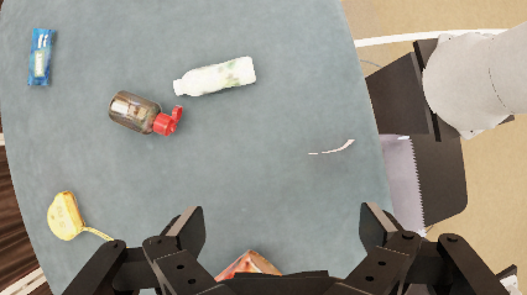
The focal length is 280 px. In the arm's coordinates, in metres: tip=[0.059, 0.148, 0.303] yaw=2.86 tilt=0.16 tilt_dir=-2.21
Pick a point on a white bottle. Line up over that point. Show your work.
White bottle: at (218, 78)
Going straight down, the gripper lands at: (272, 167)
Error right in the image ≈ -0.071 m
Error up in the image ≈ 0.125 m
Image right, in the arm's axes = (cos(yaw), sin(yaw)) = (cos(2.86), sin(2.86)) = (-0.961, 0.278)
Image up, in the arm's axes = (-sin(yaw), cos(yaw)) = (-0.278, -0.961)
Move = error right × image right + error up × image up = -0.071 × (-0.961, 0.278) + 0.125 × (-0.278, -0.961) = (0.033, -0.140) m
Target = tip + move = (0.059, 0.148) + (0.033, -0.140) = (0.092, 0.008) m
Length of the move = √(0.033² + (-0.140)²) = 0.144 m
Already lined up (within 0.02 m)? 0.144 ≥ 0.02, so no
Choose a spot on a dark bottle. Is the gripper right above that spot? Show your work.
Dark bottle: at (128, 114)
Going straight down, the gripper lands at: (272, 167)
Error right in the image ≈ -0.198 m
Error up in the image ≈ 0.084 m
Image right, in the arm's axes = (cos(yaw), sin(yaw)) = (cos(2.86), sin(2.86)) = (-0.961, 0.278)
Image up, in the arm's axes = (-sin(yaw), cos(yaw)) = (-0.278, -0.961)
Move = error right × image right + error up × image up = -0.198 × (-0.961, 0.278) + 0.084 × (-0.278, -0.961) = (0.167, -0.136) m
Target = tip + move = (0.059, 0.148) + (0.167, -0.136) = (0.226, 0.012) m
Length of the move = √(0.167² + (-0.136)²) = 0.215 m
Lined up (within 0.02 m)? 0.215 ≥ 0.02, so no
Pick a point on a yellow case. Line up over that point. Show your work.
Yellow case: at (68, 214)
Going straight down, the gripper lands at: (272, 167)
Error right in the image ≈ -0.347 m
Error up in the image ≈ -0.068 m
Image right, in the arm's axes = (cos(yaw), sin(yaw)) = (cos(2.86), sin(2.86)) = (-0.961, 0.278)
Image up, in the arm's axes = (-sin(yaw), cos(yaw)) = (-0.278, -0.961)
Move = error right × image right + error up × image up = -0.347 × (-0.961, 0.278) + (-0.068) × (-0.278, -0.961) = (0.352, -0.031) m
Target = tip + move = (0.059, 0.148) + (0.352, -0.031) = (0.411, 0.117) m
Length of the move = √(0.352² + (-0.031)²) = 0.353 m
Already lined up (within 0.02 m)? 0.353 ≥ 0.02, so no
